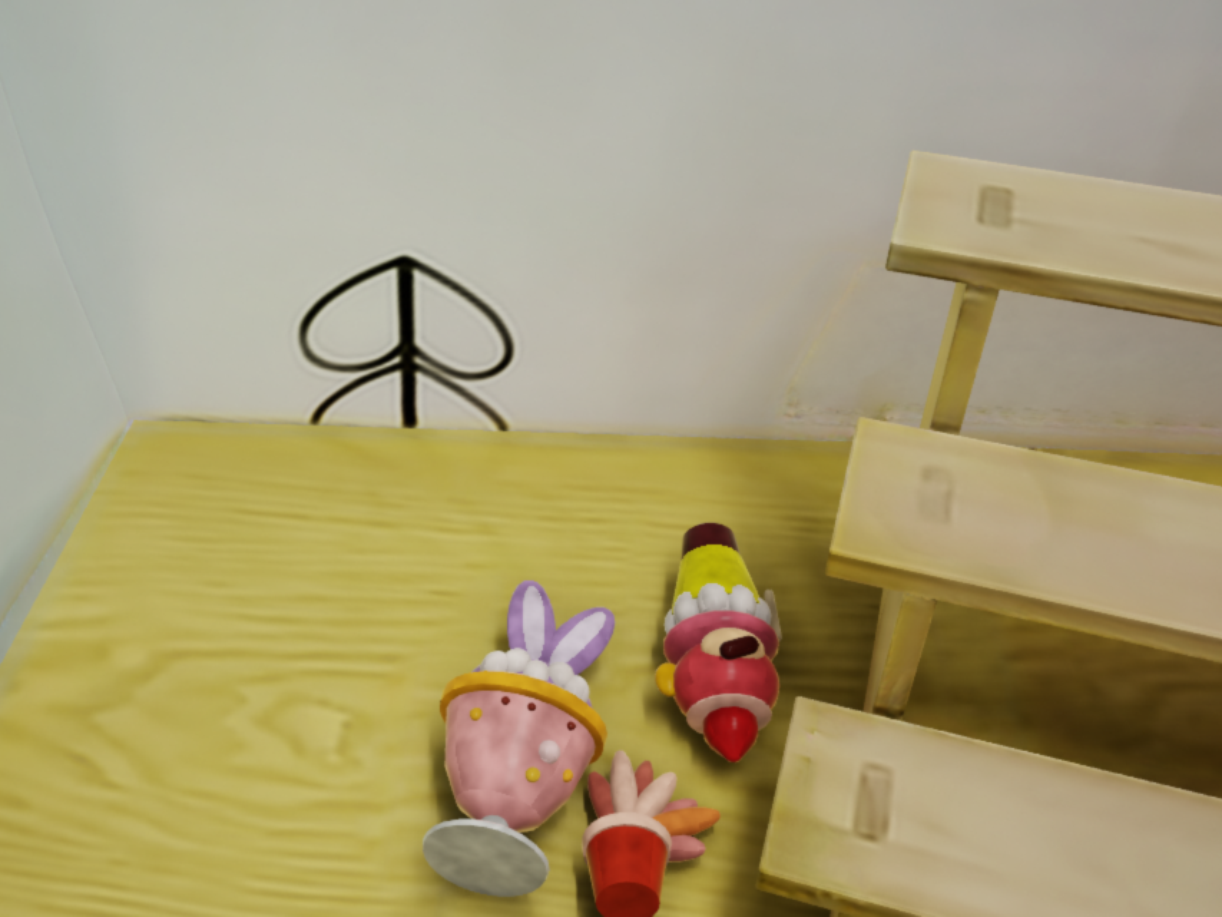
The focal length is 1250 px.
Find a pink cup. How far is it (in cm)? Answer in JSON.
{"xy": [494, 774], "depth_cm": 36.9}
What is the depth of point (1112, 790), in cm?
35.0
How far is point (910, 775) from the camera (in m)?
0.352
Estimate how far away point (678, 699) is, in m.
0.411
